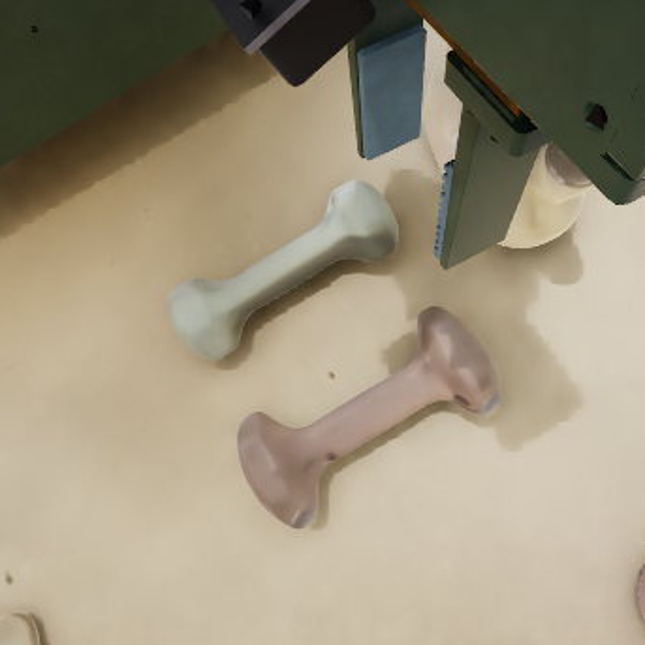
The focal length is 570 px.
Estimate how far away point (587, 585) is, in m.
0.35
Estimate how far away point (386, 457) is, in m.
0.38
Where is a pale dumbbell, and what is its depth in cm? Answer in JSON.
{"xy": [220, 314], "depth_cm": 36.3}
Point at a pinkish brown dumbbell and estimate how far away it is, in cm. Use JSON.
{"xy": [454, 373], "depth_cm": 32.1}
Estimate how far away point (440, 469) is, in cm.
37.4
